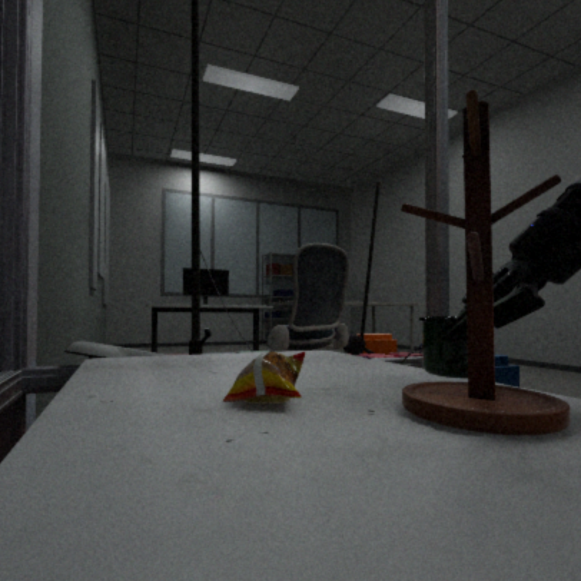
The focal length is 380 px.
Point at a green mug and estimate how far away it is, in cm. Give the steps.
Pixel: (435, 359)
Edge pixels: (443, 316), (443, 376)
Apparent span = 376 − 316 = 60 px
True span ≈ 7.9 cm
Distance from the camera = focal length × true span ÷ apparent span = 380 × 7.9 ÷ 60 = 50.0 cm
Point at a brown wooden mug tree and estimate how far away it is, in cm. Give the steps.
Pixel: (481, 394)
Edge pixels: (484, 101), (486, 433)
Apparent span = √((486 − 484)² + (433 − 101)²) = 332 px
True span ≈ 31.8 cm
Distance from the camera = focal length × true span ÷ apparent span = 380 × 31.8 ÷ 332 = 36.4 cm
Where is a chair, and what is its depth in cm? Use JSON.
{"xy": [316, 275], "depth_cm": 207.3}
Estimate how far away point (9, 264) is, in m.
0.891
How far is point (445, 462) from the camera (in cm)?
25.8
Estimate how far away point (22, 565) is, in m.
0.152
